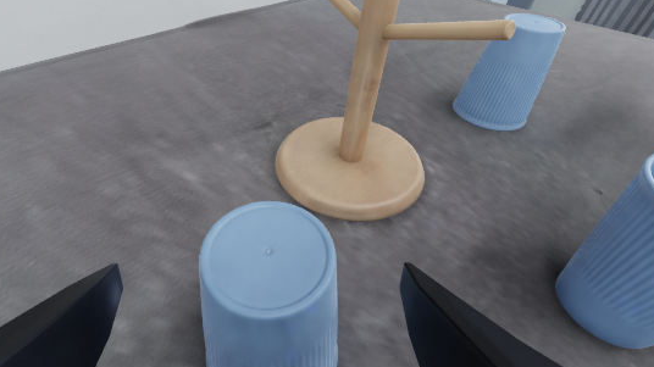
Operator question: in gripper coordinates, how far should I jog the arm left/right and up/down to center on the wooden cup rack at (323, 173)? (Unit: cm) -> 4.7 to the right; 4.6 down
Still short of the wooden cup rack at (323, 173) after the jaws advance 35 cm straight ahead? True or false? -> false
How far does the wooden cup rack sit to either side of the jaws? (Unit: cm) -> 4.7 to the right
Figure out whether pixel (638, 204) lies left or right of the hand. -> right
